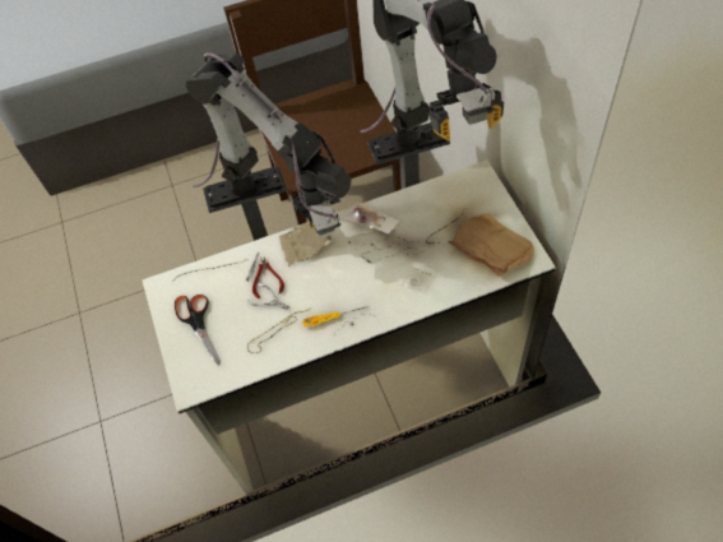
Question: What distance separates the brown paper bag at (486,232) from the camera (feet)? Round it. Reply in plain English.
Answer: It's roughly 6ft from the lens.

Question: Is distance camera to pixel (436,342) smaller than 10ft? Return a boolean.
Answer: true

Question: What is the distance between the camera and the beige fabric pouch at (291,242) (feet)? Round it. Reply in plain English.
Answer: Close to 6ft.

